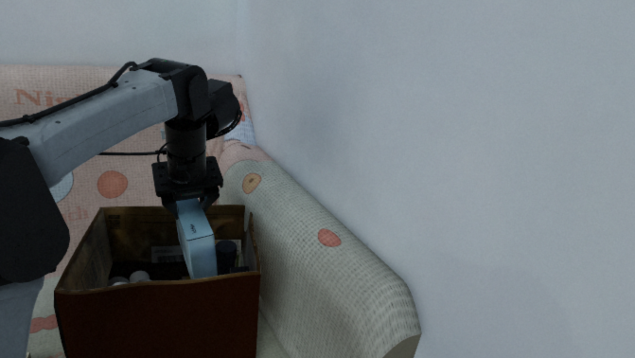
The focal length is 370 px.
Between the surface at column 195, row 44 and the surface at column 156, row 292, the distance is 27.9 inches.
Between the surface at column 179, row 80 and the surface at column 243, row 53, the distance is 23.6 inches.
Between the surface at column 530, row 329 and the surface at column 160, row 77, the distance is 18.9 inches.
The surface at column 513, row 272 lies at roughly 15.3 inches from the camera.
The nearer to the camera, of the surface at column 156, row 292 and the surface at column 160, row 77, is the surface at column 160, row 77.
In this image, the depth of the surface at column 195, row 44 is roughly 39.1 inches.
